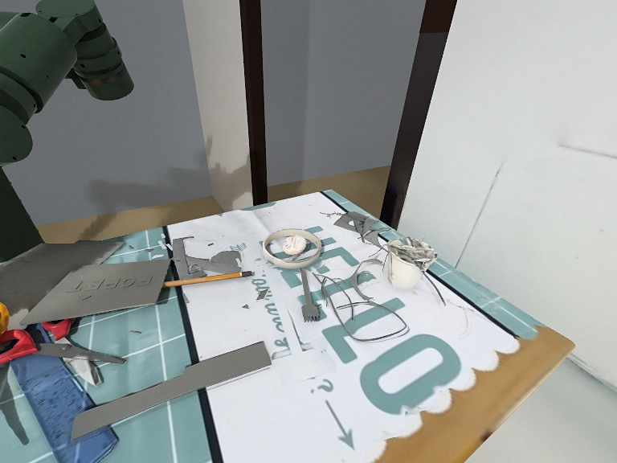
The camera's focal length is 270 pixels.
spatial distance the blue ruler at (57, 401) to the red-handled scissors at (25, 342) - 0.08 metres
Euclidean distance the long grey strip at (230, 370) to the grey embossed sheet at (104, 290) - 0.19 metres
the grey embossed sheet at (104, 290) depth from viewpoint - 0.32 metres
nearer of the flat grey scrap at (203, 265) and the blue ruler at (57, 401) - The blue ruler
